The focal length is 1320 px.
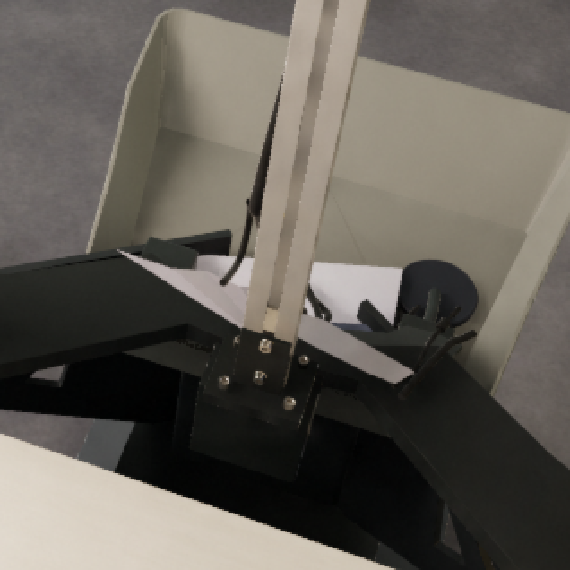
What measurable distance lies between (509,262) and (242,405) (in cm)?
32.6

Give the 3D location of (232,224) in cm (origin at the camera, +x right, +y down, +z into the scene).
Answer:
(-4.7, -5.3, 116.3)

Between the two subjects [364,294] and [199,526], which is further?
[364,294]

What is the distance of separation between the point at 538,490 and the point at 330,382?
0.559 feet

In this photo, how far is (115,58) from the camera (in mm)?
2386

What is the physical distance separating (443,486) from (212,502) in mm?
338

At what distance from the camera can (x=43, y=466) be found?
950 millimetres

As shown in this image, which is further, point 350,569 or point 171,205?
point 171,205

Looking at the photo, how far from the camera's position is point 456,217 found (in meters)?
1.207

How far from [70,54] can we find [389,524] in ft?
4.677

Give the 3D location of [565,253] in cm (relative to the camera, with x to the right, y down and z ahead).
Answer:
(46.1, -5.3, 221.6)

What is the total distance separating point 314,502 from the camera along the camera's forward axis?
126.4 cm

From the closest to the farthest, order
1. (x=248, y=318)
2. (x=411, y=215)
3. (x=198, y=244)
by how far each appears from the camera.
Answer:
(x=248, y=318) → (x=198, y=244) → (x=411, y=215)

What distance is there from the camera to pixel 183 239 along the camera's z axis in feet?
3.618

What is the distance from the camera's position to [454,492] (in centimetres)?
96.2

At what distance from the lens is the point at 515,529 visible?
3.112 ft

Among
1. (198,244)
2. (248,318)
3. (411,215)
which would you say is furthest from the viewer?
(411,215)

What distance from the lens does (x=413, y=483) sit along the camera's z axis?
3.714 feet

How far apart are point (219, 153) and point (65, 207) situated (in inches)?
37.75

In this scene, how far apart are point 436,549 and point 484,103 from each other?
40.0 cm

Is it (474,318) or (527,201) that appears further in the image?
(527,201)

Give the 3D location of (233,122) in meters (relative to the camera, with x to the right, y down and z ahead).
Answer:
(-0.048, -0.152, 1.229)

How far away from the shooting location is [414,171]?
3.991ft
